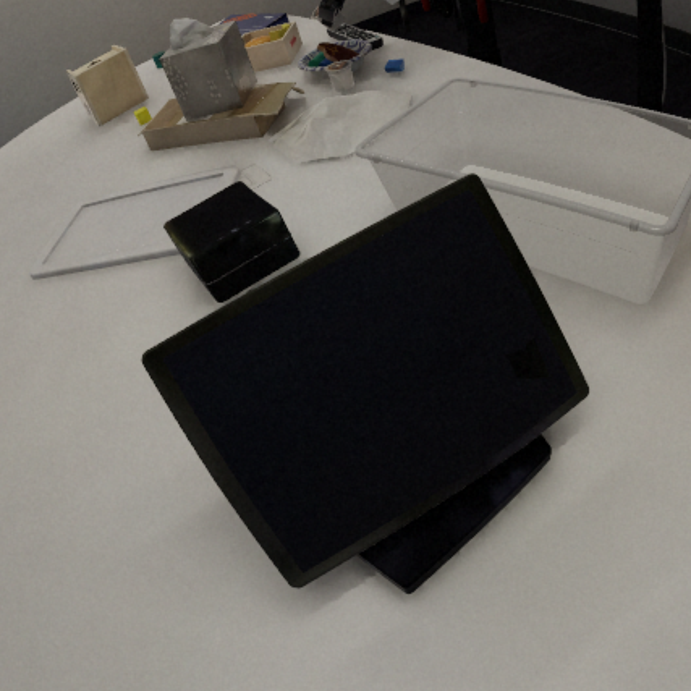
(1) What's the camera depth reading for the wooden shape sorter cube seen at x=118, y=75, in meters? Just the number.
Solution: 1.214
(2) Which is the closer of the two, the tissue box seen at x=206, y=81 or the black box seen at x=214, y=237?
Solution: black box
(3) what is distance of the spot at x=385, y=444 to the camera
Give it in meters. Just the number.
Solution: 0.380
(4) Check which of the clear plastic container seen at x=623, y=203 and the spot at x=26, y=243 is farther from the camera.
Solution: spot at x=26, y=243
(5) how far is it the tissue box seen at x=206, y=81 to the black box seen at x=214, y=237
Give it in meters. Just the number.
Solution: 0.428
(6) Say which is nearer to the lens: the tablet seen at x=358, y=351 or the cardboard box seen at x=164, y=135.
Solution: tablet
